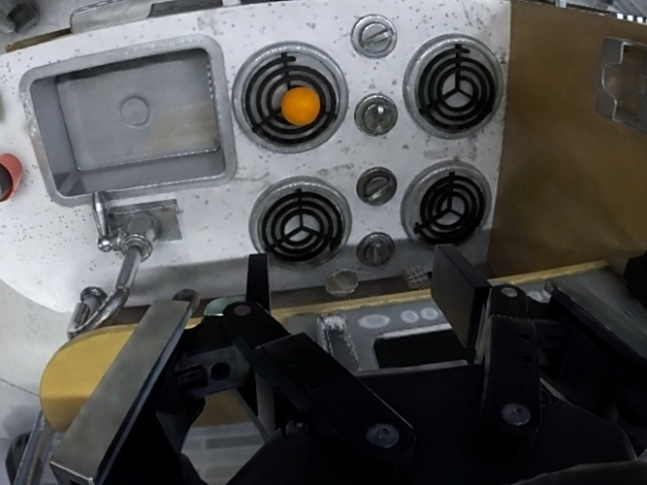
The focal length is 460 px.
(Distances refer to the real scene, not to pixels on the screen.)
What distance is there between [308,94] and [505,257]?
35.5cm

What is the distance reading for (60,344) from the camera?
1.342 m

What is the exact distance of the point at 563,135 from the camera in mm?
449

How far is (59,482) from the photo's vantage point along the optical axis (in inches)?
2.52

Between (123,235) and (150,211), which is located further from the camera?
(150,211)

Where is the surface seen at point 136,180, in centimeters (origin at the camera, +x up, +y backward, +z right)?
(7.9, -55.1, -23.6)

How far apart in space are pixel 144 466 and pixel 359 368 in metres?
0.214

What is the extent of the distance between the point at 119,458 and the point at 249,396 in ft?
0.161

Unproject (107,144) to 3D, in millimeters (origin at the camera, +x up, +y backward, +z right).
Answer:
(134, -569, -290)

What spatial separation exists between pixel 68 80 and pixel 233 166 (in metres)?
0.253

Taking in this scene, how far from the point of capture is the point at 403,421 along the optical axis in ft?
0.247

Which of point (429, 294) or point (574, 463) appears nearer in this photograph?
point (574, 463)

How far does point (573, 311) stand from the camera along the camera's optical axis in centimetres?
11.5

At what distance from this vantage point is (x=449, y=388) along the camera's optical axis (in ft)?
0.302

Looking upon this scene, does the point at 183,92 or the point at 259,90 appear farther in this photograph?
the point at 183,92

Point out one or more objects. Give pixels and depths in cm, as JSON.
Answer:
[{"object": "faucet", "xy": [127, 265], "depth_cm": 46.4}, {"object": "stove knob", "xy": [371, 33], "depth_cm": 48.0}]

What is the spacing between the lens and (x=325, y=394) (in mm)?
82

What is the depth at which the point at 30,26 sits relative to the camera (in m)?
0.847
